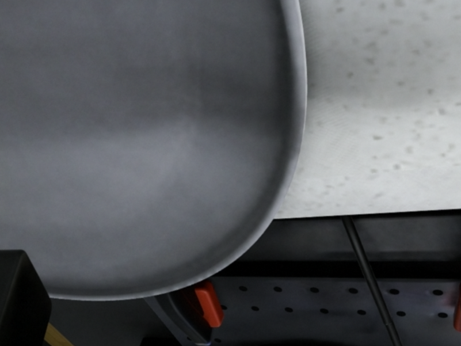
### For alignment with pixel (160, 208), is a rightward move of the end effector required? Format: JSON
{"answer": false}

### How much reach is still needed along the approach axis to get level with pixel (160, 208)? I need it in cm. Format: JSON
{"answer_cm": 5.4}

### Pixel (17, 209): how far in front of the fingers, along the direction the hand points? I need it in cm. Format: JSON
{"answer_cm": 7.0}

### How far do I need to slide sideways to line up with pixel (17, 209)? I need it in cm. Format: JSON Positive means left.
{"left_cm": 9.9}

